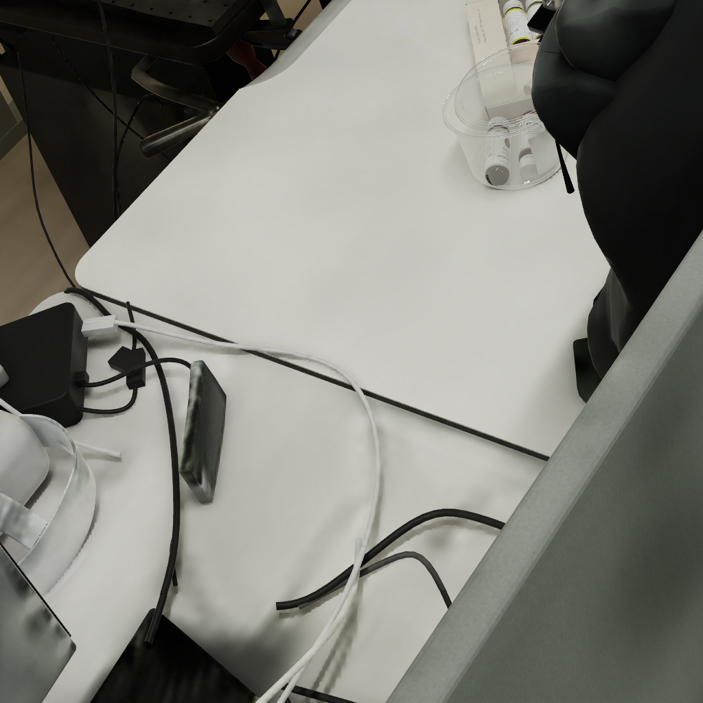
When the white bottle located at <513, 16> and the headset located at <17, 445> are compared by camera distance, the farther is the white bottle.
The actual distance between the hub located at <202, 384> and the white bottle located at <513, 16> is close to 0.6 m.
Along the camera's viewing axis, the hub located at <202, 384> is 1.3 m out.
Of pixel <649, 198> and pixel <290, 546>, the lower depth value goes to pixel <649, 198>.
The distance between the lens and pixel <87, 415> is 1.4 m.
Pixel <81, 228> is farther from the camera than pixel <220, 476> by 1.2 m.
The photo places pixel <7, 491> at a depth of 1.3 m.
